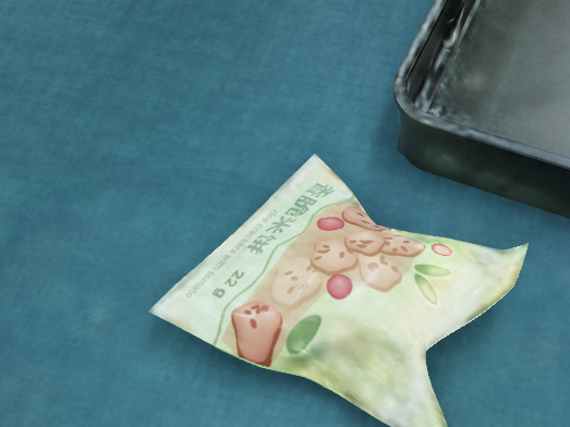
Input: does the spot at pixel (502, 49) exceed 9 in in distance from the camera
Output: yes
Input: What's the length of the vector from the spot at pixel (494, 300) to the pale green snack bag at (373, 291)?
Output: approx 1.7 in
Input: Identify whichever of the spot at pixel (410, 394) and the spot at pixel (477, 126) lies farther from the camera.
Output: The spot at pixel (477, 126).
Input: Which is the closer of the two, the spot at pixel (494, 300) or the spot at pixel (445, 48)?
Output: The spot at pixel (494, 300) is closer.
